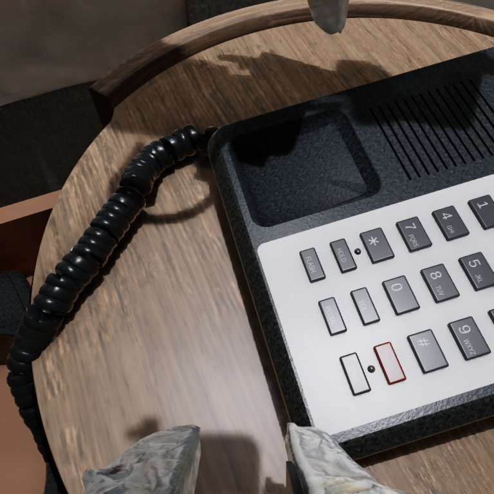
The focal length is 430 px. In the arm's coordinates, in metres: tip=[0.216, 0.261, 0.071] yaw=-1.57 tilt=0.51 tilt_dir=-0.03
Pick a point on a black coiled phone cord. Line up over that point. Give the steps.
Black coiled phone cord: pixel (80, 261)
Where the gripper would land: (241, 453)
Gap right in the image: about -0.070 m
Gap up in the image: about 0.075 m
Image right, in the arm's axes = (cos(yaw), sin(yaw)) = (cos(-1.57), sin(-1.57)) = (0.001, -1.000)
Image up, in the arm's axes = (-sin(yaw), cos(yaw)) = (1.000, 0.001)
Move = gap right * image right + gap up * image up = -0.070 * (0.001, -1.000) + 0.075 * (1.000, 0.001) = (0.075, 0.070) m
New position = tip + move = (0.216, 0.261) + (0.075, 0.070) = (0.291, 0.331) m
Distance to move = sqrt(0.075^2 + 0.070^2) = 0.103 m
Lined up to begin with (within 0.02 m)? 0.103 >= 0.02, so no
